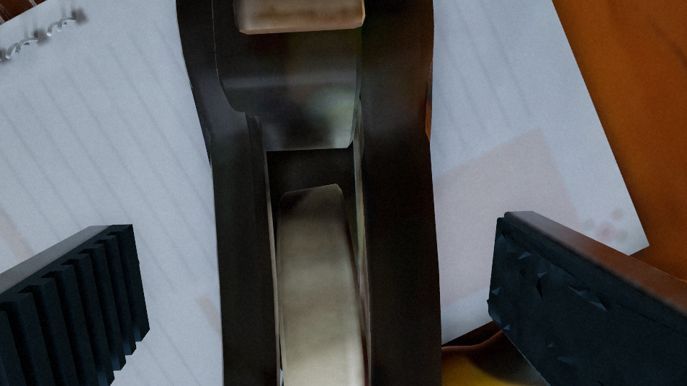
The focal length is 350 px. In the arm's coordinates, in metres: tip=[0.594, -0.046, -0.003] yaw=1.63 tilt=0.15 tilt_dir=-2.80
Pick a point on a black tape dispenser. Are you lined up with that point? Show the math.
Black tape dispenser: at (302, 165)
Spot straight below the gripper: (318, 240)
Error right in the image ~ -0.005 m
Error up in the image ~ 0.021 m
Image right, in the arm's axes = (cos(yaw), sin(yaw)) = (cos(1.63), sin(1.63)) = (-0.059, 0.998)
Image up, in the arm's axes = (-sin(yaw), cos(yaw)) = (-0.998, -0.059)
Move = error right * image right + error up * image up = -0.005 * (-0.059, 0.998) + 0.021 * (-0.998, -0.059) = (-0.021, -0.006) m
New position = tip + move = (0.594, -0.046) + (-0.021, -0.006) = (0.573, -0.052) m
Length of the move = sqrt((-0.021)**2 + (-0.006)**2) = 0.022 m
Lined up (within 0.02 m)? 0.022 >= 0.02, so no
